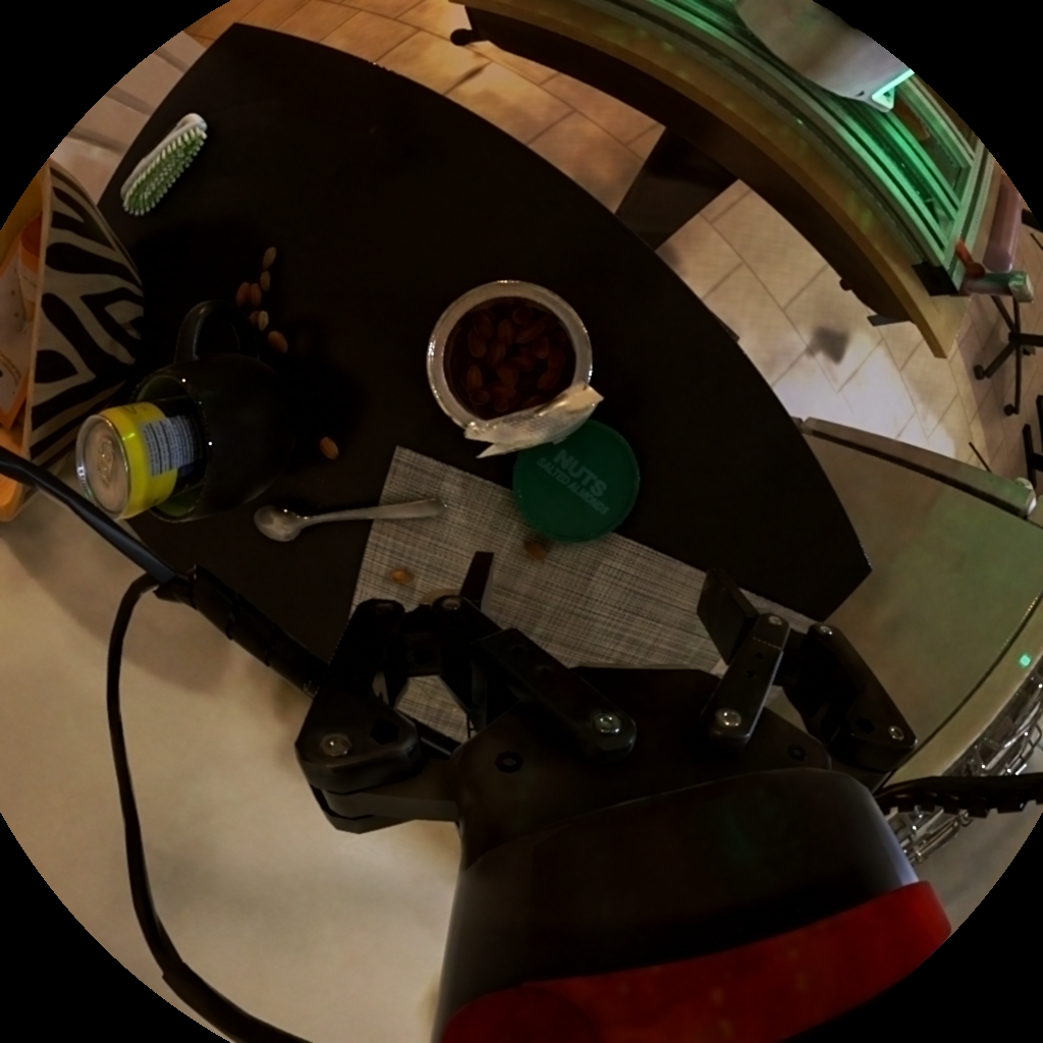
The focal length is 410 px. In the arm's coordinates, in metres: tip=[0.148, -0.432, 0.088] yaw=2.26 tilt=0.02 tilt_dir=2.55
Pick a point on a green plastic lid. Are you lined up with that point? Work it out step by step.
Green plastic lid: at (569, 503)
Spot straight below the gripper: (571, 491)
Gap right in the picture ≈ 0.001 m
Gap up in the picture ≈ -0.008 m
Picture right, in the arm's axes = (cos(yaw), sin(yaw)) = (cos(2.26), sin(2.26)) = (-0.636, 0.772)
Picture up, in the arm's axes = (-sin(yaw), cos(yaw)) = (-0.772, -0.636)
Move = gap right × picture right + gap up × picture up = 0.001 × (-0.636, 0.772) + (-0.008) × (-0.772, -0.636) = (0.006, 0.006) m
New position = tip + move = (0.148, -0.432) + (0.006, 0.006) = (0.154, -0.426) m
Length of the move = √(0.006² + 0.006²) = 0.008 m
Lined up (within 0.02 m)? 0.008 < 0.02, so yes
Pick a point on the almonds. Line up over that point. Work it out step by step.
Almonds: at (470, 384)
Spot straight below the gripper: (571, 491)
Gap right in the picture ≈ -0.068 m
Gap up in the picture ≈ 0.067 m
Picture right, in the arm's axes = (cos(yaw), sin(yaw)) = (cos(2.26), sin(2.26)) = (-0.636, 0.772)
Picture up, in the arm's axes = (-sin(yaw), cos(yaw)) = (-0.772, -0.636)
Move = gap right × picture right + gap up × picture up = -0.068 × (-0.636, 0.772) + 0.067 × (-0.772, -0.636) = (-0.008, -0.095) m
New position = tip + move = (0.148, -0.432) + (-0.008, -0.095) = (0.140, -0.527) m
Length of the move = √((-0.008)² + (-0.095)²) = 0.095 m
Lined up already (within 0.02 m)? 0.095 ≥ 0.02, so no
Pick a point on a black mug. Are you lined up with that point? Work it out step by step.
Black mug: at (241, 454)
Spot straight below the gripper: (571, 491)
Gap right in the picture ≈ -0.191 m
Gap up in the picture ≈ 0.031 m
Picture right, in the arm's axes = (cos(yaw), sin(yaw)) = (cos(2.26), sin(2.26)) = (-0.636, 0.772)
Picture up, in the arm's axes = (-sin(yaw), cos(yaw)) = (-0.772, -0.636)
Move = gap right × picture right + gap up × picture up = -0.191 × (-0.636, 0.772) + 0.031 × (-0.772, -0.636) = (0.098, -0.167) m
New position = tip + move = (0.148, -0.432) + (0.098, -0.167) = (0.246, -0.599) m
Length of the move = √(0.098² + (-0.167)²) = 0.194 m
Lined up (within 0.02 m)? 0.194 ≥ 0.02, so no
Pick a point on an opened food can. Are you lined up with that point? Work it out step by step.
Opened food can: at (506, 430)
Spot straight below the gripper: (571, 491)
Gap right in the picture ≈ -0.044 m
Gap up in the picture ≈ 0.046 m
Picture right, in the arm's axes = (cos(yaw), sin(yaw)) = (cos(2.26), sin(2.26)) = (-0.636, 0.772)
Picture up, in the arm's axes = (-sin(yaw), cos(yaw)) = (-0.772, -0.636)
Move = gap right × picture right + gap up × picture up = -0.044 × (-0.636, 0.772) + 0.046 × (-0.772, -0.636) = (-0.008, -0.063) m
New position = tip + move = (0.148, -0.432) + (-0.008, -0.063) = (0.140, -0.495) m
Length of the move = √((-0.008)² + (-0.063)²) = 0.064 m
Lined up (within 0.02 m)? 0.064 ≥ 0.02, so no
